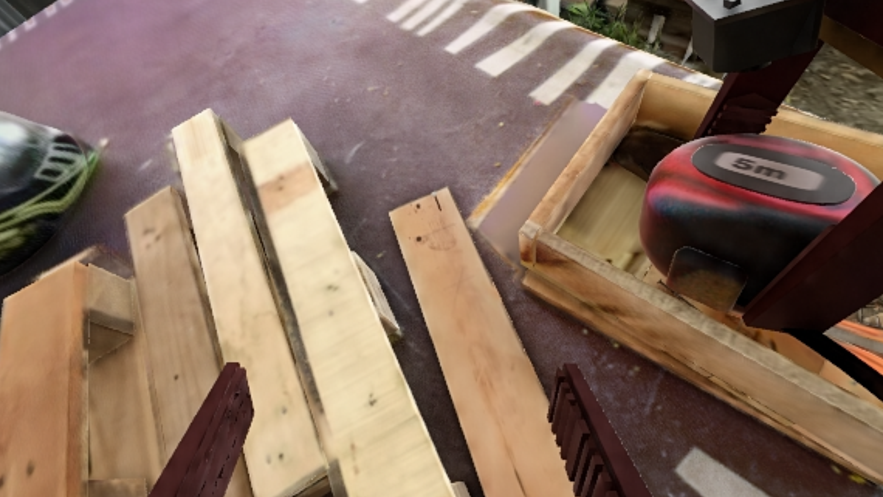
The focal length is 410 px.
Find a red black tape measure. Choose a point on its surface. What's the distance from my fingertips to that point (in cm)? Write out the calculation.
Where the fingertips would meet: at (401, 391), depth ≈ 12.9 cm
Red black tape measure: at (725, 197), depth ≈ 14.6 cm
Ahead = object depth - fingertip depth = 14.6 - 12.9 = 1.7 cm
Right of the fingertips ≈ 11.6 cm
Down from the fingertips ≈ -6.1 cm
Straight-line distance = sqrt(ahead^2 + right^2 + down^2) = sqrt(1.7^2 + 11.6^2 + (-6.1)^2) = 13.2 cm
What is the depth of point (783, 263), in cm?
13.2
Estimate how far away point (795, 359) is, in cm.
34.3
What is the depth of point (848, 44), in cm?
11.2
